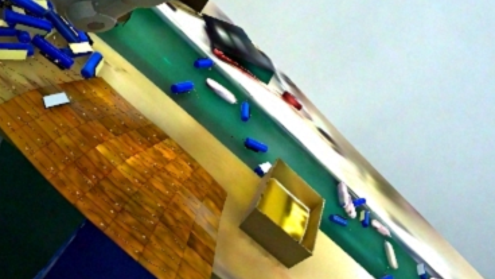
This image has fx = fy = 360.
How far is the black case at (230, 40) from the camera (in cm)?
103.8
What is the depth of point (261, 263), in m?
0.717
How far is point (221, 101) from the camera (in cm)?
97.4
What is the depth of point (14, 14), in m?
0.568
